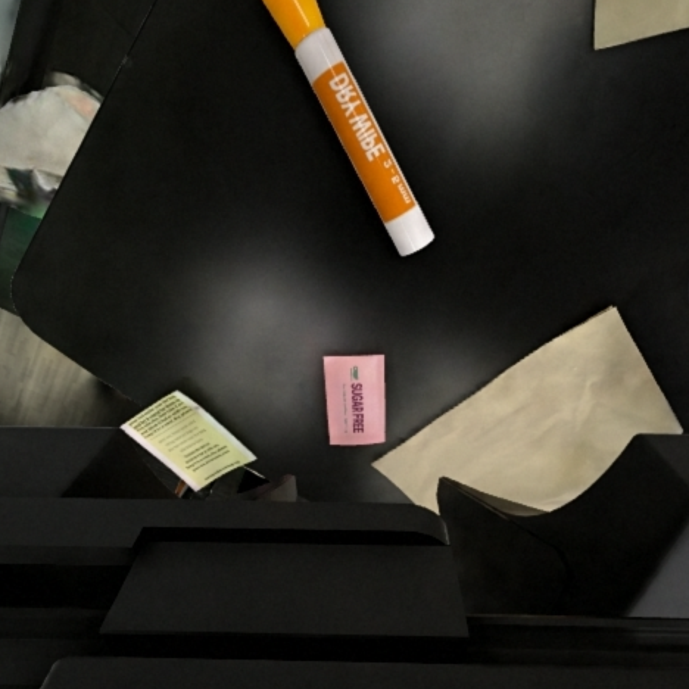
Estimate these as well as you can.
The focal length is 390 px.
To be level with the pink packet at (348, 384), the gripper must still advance 8 cm.
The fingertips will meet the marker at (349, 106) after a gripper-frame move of 1 cm to the left, 13 cm up and 8 cm forward.
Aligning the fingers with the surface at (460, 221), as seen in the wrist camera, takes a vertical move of 8 cm up.
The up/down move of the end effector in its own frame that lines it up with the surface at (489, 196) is 9 cm up.
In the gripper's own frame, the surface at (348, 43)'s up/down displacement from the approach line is 15 cm up.
